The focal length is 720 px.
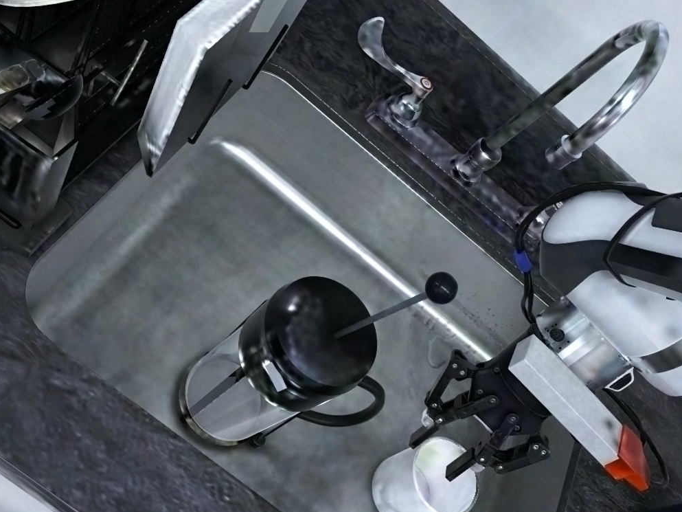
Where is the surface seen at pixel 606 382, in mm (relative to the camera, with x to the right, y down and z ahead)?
(238, 113, 644)

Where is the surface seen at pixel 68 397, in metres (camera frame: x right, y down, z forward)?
(-0.200, 0.104, 0.524)

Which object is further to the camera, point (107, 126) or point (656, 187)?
point (656, 187)

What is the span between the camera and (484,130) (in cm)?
86.8

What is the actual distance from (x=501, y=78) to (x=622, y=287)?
376mm

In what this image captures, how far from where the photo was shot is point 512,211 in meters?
0.847

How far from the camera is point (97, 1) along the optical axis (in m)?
0.514

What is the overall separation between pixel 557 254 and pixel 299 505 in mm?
384

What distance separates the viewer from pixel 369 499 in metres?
0.776

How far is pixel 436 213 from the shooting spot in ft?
2.713

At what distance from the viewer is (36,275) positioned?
0.592 m

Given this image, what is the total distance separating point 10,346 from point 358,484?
0.408 metres

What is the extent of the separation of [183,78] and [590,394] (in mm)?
418

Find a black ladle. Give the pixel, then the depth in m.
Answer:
(73,92), 0.456 m

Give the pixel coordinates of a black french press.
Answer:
(220,397)

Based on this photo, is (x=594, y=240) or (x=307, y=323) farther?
(x=307, y=323)

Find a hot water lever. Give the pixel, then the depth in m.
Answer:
[375, 31], 0.734 m

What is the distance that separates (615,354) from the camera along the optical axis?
0.623 m

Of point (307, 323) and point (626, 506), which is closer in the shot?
point (307, 323)

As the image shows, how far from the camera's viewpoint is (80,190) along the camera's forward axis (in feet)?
1.967
